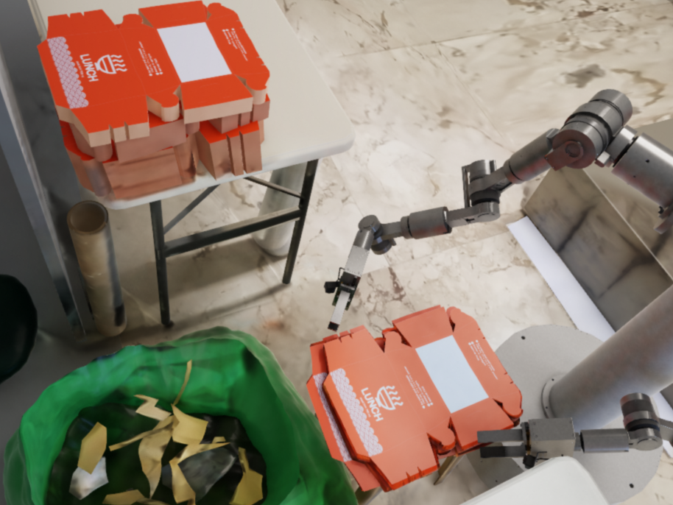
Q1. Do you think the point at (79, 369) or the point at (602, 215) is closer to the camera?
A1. The point at (79, 369).

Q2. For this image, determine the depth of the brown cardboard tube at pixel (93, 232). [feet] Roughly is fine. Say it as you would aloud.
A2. Five feet.

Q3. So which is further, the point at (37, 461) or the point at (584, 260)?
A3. The point at (584, 260).

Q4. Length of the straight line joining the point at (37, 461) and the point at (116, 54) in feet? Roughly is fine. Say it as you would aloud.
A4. Three feet.

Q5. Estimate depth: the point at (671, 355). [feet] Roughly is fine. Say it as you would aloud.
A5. Four feet.

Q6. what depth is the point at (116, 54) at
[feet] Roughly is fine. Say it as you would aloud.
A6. Four feet.

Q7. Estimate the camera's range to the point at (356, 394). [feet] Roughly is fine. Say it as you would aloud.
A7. Five feet.

